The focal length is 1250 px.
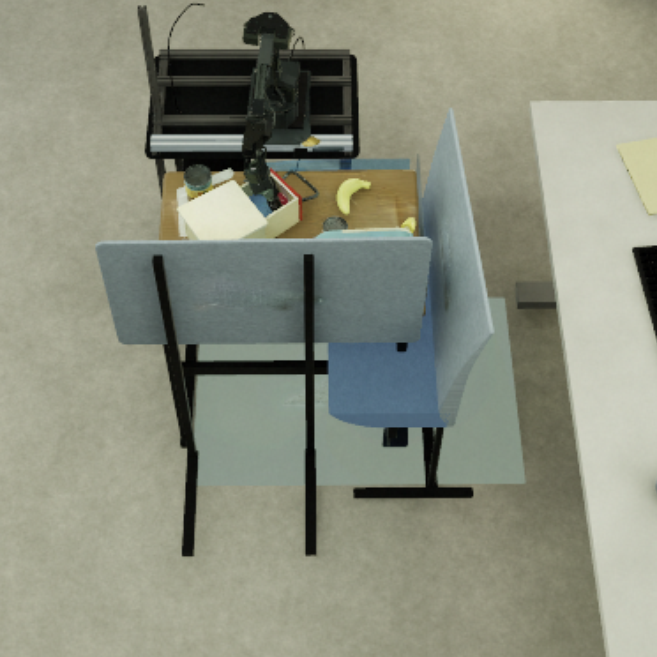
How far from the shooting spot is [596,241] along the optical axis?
9.131 feet

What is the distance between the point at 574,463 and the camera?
329.2cm

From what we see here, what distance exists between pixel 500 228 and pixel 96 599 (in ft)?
5.140

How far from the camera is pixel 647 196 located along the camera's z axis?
2.841 meters

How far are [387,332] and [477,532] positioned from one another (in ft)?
2.232

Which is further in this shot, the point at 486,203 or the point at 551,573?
the point at 486,203

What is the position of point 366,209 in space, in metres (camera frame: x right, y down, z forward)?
(0.088, -0.278, 2.897)

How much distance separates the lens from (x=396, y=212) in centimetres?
289.3

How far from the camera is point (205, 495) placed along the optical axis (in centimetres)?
323.4

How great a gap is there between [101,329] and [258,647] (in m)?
1.009

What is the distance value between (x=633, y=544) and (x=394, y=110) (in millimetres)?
1924

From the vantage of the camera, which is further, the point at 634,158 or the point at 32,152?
the point at 32,152

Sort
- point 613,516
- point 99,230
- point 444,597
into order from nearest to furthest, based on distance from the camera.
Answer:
point 613,516 < point 444,597 < point 99,230

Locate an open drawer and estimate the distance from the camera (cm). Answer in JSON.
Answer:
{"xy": [276, 223], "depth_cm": 281.2}

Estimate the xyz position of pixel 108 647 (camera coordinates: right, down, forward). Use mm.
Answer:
(-527, 762, 3023)

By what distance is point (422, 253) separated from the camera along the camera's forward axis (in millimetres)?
2543

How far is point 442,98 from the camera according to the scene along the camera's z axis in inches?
156.20

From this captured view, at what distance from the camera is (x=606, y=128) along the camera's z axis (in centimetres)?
296.0
